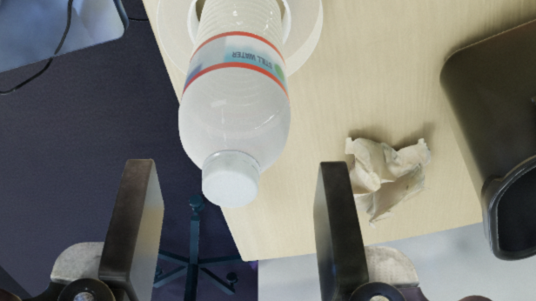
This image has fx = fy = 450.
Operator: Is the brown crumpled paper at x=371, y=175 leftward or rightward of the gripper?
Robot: right
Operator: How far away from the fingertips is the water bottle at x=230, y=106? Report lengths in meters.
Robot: 0.099 meters
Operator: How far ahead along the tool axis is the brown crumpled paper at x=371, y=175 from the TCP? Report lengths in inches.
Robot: 7.8 inches
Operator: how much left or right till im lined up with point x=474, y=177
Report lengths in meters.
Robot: right 0.181 meters
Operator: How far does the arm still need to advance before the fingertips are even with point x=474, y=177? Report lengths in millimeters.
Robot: 139 millimeters
